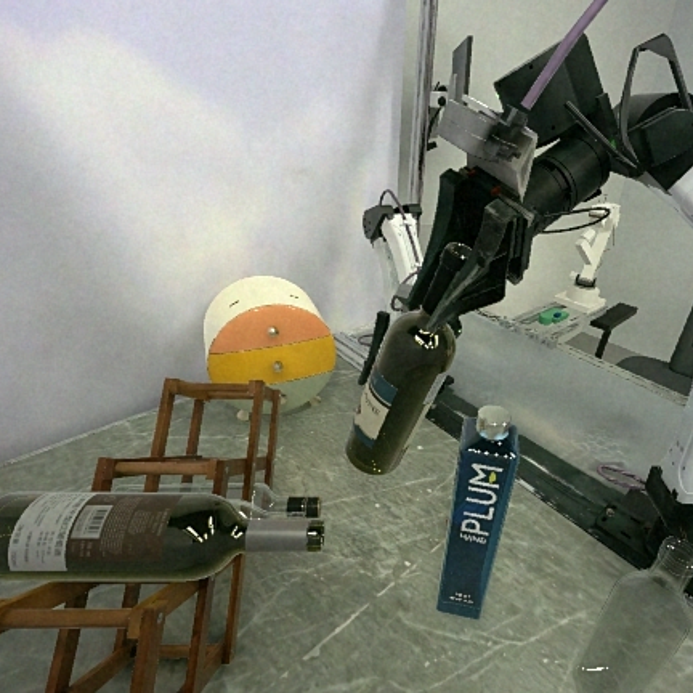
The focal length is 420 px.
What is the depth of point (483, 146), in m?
0.284
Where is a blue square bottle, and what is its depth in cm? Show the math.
Pixel: (475, 515)
Opposite edges: (449, 514), (503, 523)
Span in pixels = √((503 − 449)² + (523 − 514)²) = 55 px
Actual span ≈ 5.8 cm
Depth = focal length × actual span / span in pixels = 420 × 5.8 / 55 = 44.3 cm
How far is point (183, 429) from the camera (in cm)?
84.1
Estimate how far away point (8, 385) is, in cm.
75.1
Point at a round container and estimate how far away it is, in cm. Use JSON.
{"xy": [244, 318], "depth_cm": 75.2}
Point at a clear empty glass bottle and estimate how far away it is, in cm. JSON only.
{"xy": [632, 629], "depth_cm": 38.7}
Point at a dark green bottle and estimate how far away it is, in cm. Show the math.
Pixel: (389, 414)
Opposite edges: (381, 342), (446, 375)
Span in pixels = √((446 − 381)² + (375 − 342)²) = 73 px
Actual span ≈ 7.1 cm
Depth = focal length × actual span / span in pixels = 420 × 7.1 / 73 = 40.8 cm
